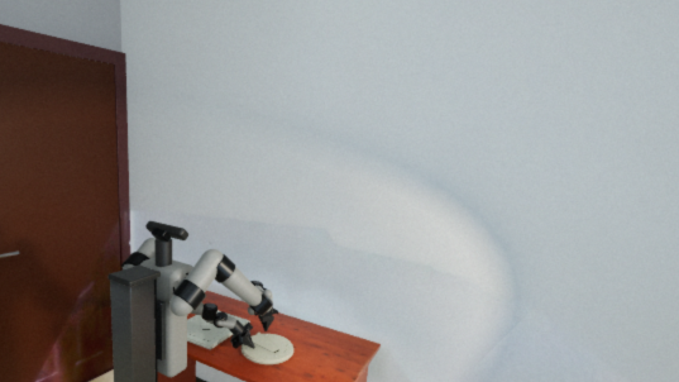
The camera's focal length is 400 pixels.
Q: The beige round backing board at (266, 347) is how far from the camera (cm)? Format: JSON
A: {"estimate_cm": 172}
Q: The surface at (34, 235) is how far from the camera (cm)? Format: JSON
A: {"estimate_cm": 203}
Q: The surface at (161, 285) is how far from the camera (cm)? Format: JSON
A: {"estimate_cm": 131}
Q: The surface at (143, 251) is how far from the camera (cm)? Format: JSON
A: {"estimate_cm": 144}
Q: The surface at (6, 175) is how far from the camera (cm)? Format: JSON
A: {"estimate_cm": 188}
